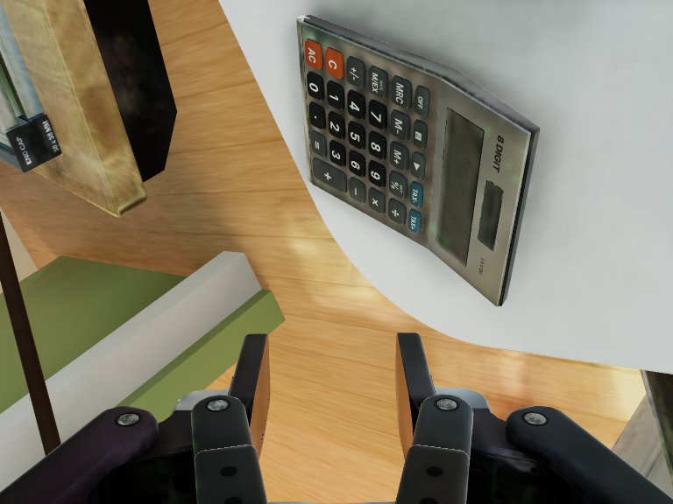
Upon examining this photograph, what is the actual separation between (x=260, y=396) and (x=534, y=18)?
0.192 m

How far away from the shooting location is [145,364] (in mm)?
1962

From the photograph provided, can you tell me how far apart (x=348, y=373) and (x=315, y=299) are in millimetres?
267

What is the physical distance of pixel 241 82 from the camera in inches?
66.91

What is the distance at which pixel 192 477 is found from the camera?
0.157 m

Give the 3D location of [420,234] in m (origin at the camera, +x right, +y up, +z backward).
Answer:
(0.044, 0.009, -0.380)

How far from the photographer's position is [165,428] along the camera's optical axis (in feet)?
0.529

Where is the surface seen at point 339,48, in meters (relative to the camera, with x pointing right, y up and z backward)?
(0.001, 0.098, -0.346)

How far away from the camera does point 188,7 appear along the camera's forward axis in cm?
167.4

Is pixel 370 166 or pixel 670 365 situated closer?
pixel 670 365

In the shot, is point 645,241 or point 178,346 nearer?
point 645,241

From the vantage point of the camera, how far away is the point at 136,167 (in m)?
0.614

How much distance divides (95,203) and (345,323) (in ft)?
4.569

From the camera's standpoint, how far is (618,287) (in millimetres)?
333

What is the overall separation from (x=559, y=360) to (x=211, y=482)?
1.463m

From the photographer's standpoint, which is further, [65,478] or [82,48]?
[82,48]

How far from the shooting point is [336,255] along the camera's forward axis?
183.6cm
